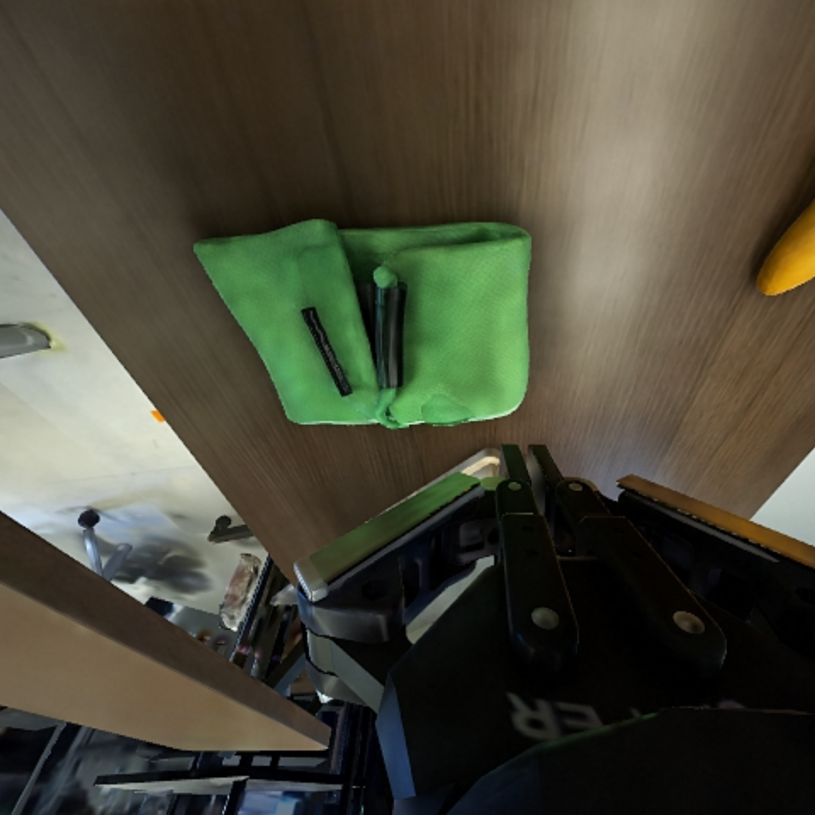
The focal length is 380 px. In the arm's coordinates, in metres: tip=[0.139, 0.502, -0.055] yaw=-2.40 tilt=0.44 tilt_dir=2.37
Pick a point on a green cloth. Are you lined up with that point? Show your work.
Green cloth: pixel (466, 331)
Spot straight below the gripper: (510, 405)
Error right in the picture: about -0.024 m
Error up in the picture: about 0.041 m
Picture right, in the arm's axes = (cos(yaw), sin(yaw)) = (cos(-2.40), sin(-2.40)) = (-0.737, -0.675)
Picture up, in the arm's axes = (-sin(yaw), cos(yaw)) = (0.675, -0.737)
Move = error right * picture right + error up * picture up = -0.024 * (-0.737, -0.675) + 0.041 * (0.675, -0.737) = (0.045, -0.014) m
New position = tip + move = (0.139, 0.502) + (0.045, -0.014) = (0.184, 0.488) m
Distance to move = sqrt(0.045^2 + (-0.014)^2) = 0.047 m
Lined up (within 0.02 m)? 0.047 >= 0.02, so no
